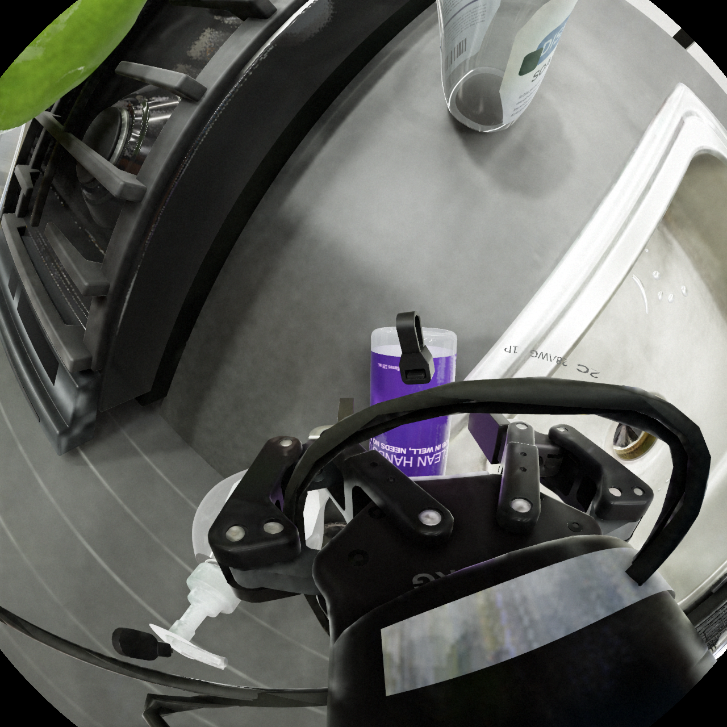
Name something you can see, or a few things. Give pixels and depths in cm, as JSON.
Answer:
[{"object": "grate", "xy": [91, 343], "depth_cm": 15.1}]

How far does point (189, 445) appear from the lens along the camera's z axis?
0.270 m

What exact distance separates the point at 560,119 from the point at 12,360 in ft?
1.501

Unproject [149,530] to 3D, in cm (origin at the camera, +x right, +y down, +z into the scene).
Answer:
(-16.1, 12.6, 17.8)

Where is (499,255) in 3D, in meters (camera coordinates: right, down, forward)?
(0.083, -0.066, 0.174)

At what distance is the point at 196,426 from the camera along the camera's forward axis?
26.1 centimetres

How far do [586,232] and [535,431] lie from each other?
5.22 inches

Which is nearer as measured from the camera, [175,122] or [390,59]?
[175,122]

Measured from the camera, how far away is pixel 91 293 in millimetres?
127

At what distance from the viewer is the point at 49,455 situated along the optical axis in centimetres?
15.4

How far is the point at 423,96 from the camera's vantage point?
0.514 feet

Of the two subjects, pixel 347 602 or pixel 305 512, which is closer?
pixel 347 602

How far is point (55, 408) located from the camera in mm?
154

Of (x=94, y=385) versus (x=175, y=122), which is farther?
(x=94, y=385)

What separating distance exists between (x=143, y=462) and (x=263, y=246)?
20.6cm

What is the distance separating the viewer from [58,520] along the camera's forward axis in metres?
0.128

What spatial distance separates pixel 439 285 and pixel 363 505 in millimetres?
137

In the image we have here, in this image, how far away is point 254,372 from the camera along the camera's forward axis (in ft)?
0.760
